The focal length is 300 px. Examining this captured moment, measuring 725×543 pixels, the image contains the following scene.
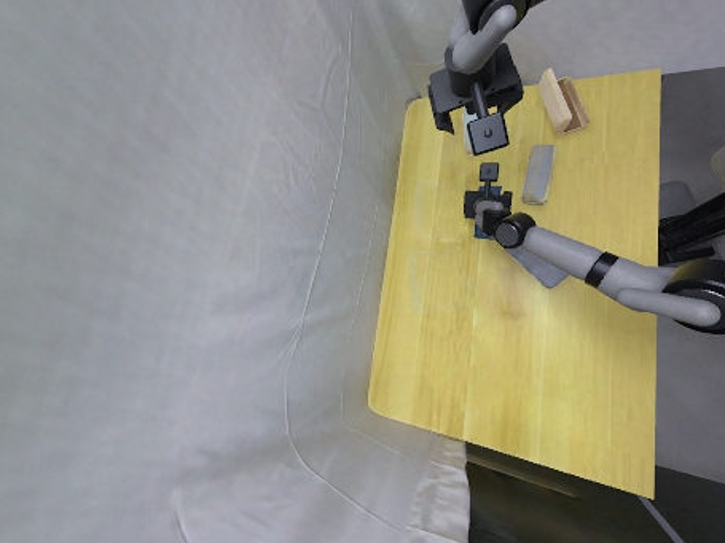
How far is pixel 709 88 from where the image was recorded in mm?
1182

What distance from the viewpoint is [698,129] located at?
1185mm

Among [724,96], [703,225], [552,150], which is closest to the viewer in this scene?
[552,150]

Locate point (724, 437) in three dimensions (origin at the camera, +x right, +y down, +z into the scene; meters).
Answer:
(1.373, 0.596, 1.073)

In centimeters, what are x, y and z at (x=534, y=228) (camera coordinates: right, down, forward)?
(35.8, -8.8, 55.7)

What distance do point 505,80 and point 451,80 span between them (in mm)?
68

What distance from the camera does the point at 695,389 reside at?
1.118 metres

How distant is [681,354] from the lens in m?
1.145

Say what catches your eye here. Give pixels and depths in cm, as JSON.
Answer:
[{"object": "grey glasses case", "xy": [539, 158], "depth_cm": 75.4}, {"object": "beige glasses case", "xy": [568, 99], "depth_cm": 77.2}]

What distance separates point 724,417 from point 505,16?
167.3 cm

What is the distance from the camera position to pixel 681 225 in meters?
0.893

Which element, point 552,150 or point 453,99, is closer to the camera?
point 453,99

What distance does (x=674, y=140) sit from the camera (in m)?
1.217

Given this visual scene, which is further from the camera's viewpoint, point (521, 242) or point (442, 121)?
point (521, 242)

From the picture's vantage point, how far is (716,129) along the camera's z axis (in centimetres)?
116.1

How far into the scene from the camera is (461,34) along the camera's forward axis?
31.3 centimetres

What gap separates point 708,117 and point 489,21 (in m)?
1.736

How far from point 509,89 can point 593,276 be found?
1.108 ft
